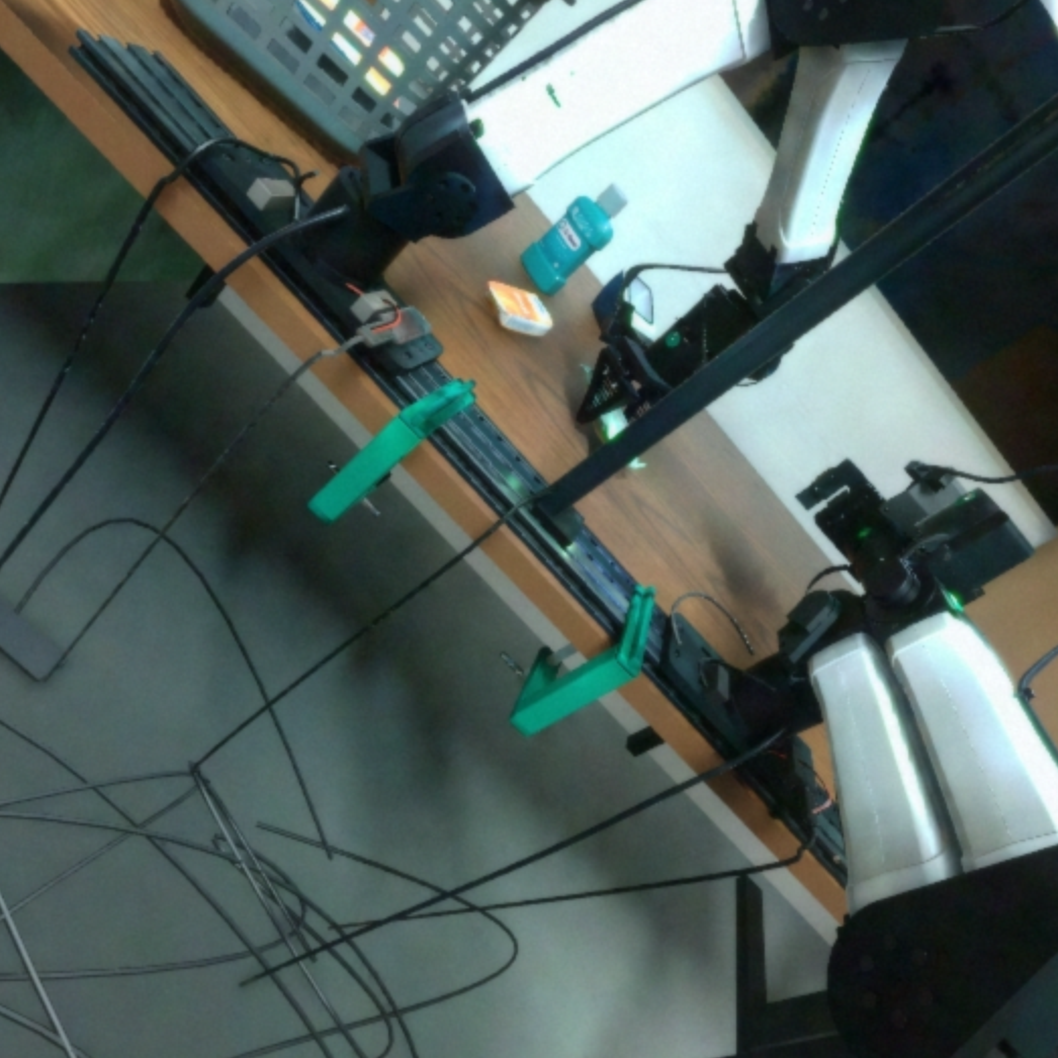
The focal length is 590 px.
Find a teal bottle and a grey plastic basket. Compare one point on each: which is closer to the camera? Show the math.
Teal bottle: at (557, 245), depth ≈ 82.3 cm
Grey plastic basket: at (304, 73), depth ≈ 52.8 cm
Compare the depths: 52.8 < 82.3
Closer: grey plastic basket
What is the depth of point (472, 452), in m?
0.446
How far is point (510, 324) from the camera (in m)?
0.662
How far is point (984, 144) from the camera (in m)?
0.994
